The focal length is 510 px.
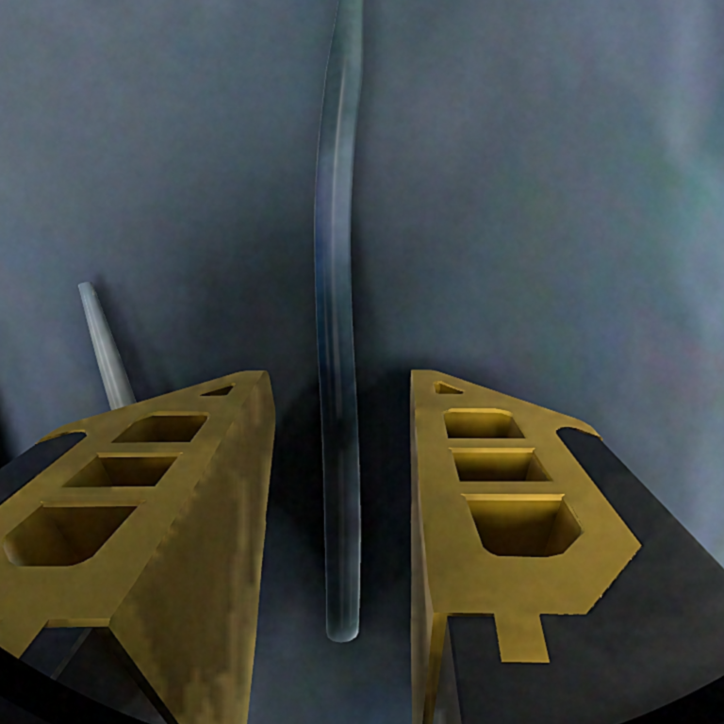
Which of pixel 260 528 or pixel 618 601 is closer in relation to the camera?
pixel 618 601

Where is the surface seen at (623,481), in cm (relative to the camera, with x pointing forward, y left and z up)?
(5.8, -3.0, -1.4)

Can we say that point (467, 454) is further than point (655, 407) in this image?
No

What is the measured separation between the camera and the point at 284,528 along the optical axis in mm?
114

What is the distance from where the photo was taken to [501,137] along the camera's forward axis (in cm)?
10.4

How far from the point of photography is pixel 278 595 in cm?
11.5

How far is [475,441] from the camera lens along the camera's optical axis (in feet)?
0.22

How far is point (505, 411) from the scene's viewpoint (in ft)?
0.26

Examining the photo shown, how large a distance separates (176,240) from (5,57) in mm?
50

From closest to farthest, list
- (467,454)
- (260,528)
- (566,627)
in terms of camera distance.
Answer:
(566,627)
(467,454)
(260,528)

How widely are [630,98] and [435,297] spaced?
0.06 meters

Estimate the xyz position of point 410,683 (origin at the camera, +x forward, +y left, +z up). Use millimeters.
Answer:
(118, -11, -72)

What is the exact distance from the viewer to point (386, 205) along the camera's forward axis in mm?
105

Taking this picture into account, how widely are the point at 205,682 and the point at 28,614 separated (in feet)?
0.10

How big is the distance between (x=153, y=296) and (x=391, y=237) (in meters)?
0.05

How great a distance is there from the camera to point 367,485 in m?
0.11

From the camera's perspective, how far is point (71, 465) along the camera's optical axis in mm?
66
